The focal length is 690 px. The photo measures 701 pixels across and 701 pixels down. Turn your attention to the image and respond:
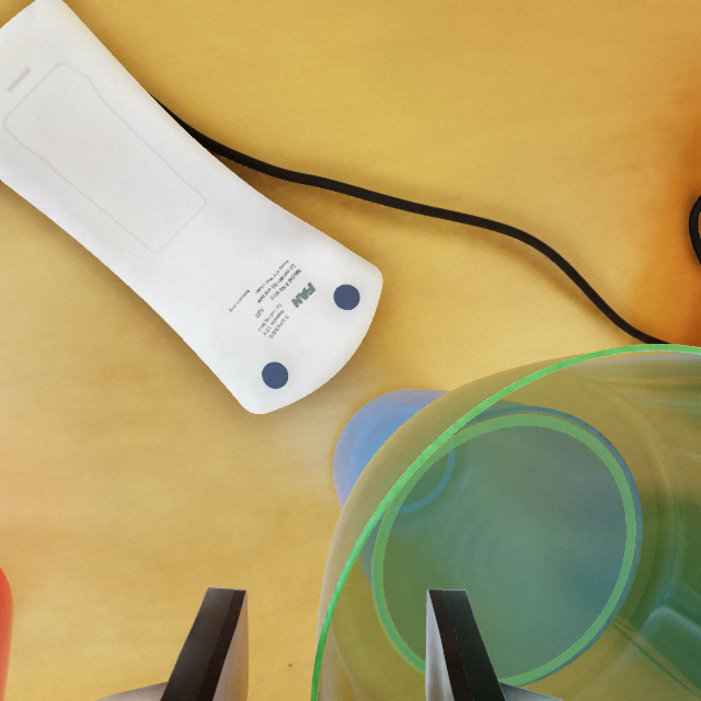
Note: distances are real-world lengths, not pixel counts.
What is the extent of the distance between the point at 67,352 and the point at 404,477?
0.148 metres

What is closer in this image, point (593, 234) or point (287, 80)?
point (287, 80)

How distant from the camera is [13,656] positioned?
22.9 cm

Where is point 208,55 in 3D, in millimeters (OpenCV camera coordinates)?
(-45, -94, 219)

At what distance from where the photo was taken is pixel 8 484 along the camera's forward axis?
22.1 centimetres

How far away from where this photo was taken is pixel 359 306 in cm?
21.3

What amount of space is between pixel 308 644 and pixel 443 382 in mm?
110

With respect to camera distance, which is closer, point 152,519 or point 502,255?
point 152,519

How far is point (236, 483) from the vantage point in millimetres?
241

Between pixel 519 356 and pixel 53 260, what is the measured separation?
0.168 m

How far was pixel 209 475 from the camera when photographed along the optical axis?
238 millimetres

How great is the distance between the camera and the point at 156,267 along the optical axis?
0.665 feet

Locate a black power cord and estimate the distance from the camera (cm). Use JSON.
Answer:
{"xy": [572, 272], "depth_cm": 25.1}

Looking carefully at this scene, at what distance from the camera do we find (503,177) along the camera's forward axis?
25.2 centimetres

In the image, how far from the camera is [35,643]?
9.05 inches

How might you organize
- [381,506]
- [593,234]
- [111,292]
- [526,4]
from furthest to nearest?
[593,234], [526,4], [111,292], [381,506]

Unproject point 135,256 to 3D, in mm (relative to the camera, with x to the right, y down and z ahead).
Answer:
(-63, -27, 201)

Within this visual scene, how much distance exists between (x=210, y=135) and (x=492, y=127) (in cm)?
10.0
